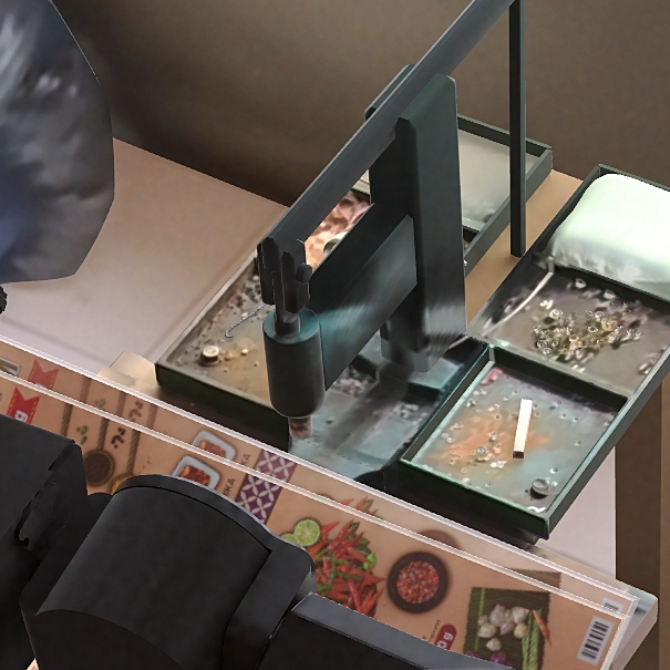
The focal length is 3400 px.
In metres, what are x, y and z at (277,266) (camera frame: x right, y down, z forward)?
(-0.040, -0.047, 2.344)

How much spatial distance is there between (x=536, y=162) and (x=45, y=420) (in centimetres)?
48.1

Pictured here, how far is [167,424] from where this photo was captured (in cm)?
254.2

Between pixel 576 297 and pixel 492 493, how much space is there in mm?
217

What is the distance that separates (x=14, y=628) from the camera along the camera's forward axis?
1.917 meters

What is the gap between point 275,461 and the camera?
2.508 metres

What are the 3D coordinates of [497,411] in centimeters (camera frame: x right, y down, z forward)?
(12.4, 5.8, 259.4)

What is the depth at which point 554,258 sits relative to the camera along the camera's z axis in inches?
105.84

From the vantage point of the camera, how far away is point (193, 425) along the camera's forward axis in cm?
253.6

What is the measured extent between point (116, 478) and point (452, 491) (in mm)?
250

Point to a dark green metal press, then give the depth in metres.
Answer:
[392, 315], 2.573 metres

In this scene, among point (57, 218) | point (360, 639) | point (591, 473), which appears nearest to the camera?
point (360, 639)

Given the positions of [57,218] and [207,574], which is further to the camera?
[57,218]

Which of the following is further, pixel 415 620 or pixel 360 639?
pixel 415 620

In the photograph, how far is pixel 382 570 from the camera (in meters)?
2.451

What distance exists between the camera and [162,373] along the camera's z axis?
2635mm

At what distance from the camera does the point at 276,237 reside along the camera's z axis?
2333 millimetres

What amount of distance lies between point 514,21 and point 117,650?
856mm
